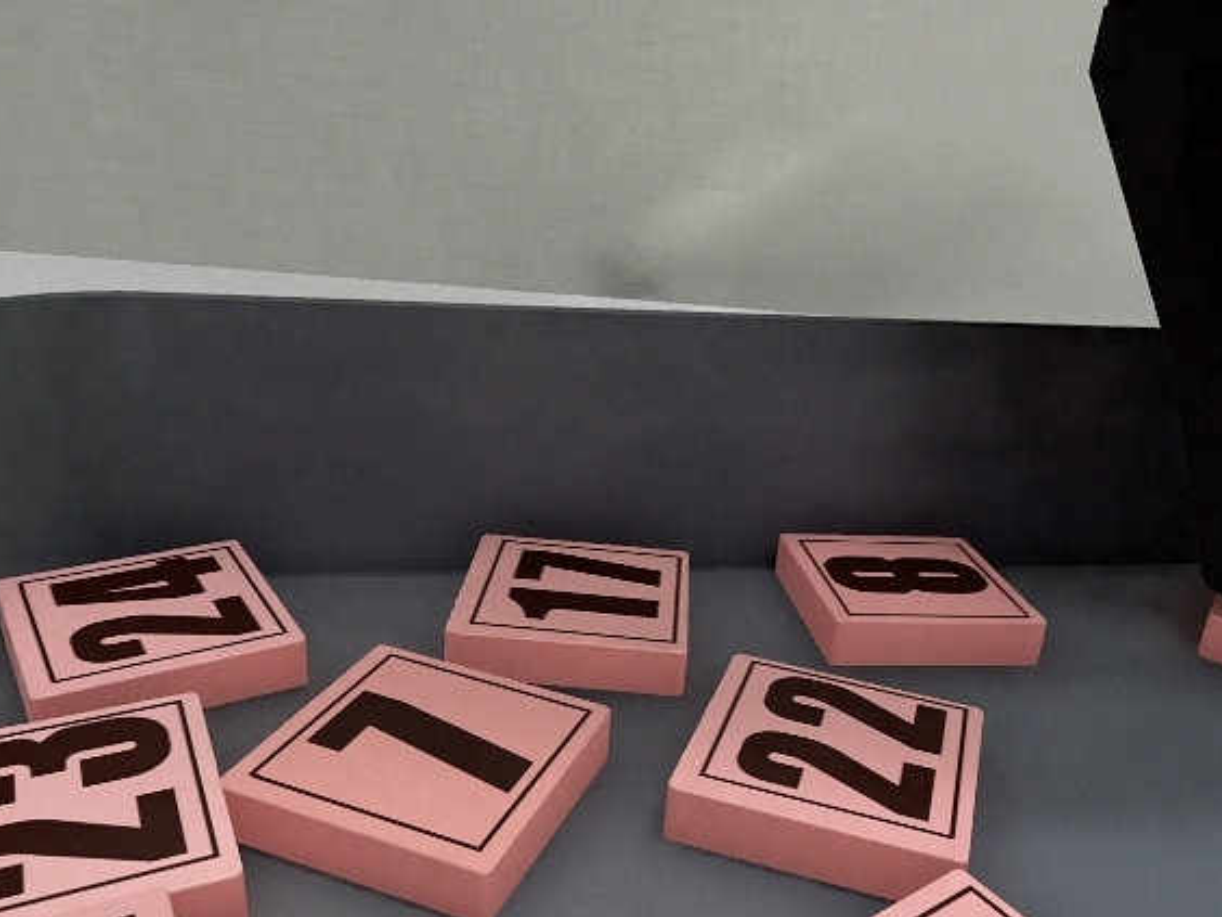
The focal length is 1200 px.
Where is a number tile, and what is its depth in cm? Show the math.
Location: (583, 597)
Edge pixels: (455, 604), (686, 624)
Apparent span = √((686 - 455)² + (624 - 604)²) = 232 px
Actual span ≈ 3.0 cm
Distance from the camera = focal length · actual span / apparent span = 1200 · 3.0 / 232 = 15.5 cm
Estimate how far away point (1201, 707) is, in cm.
15.8
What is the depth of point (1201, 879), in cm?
12.5
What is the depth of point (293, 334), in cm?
16.4
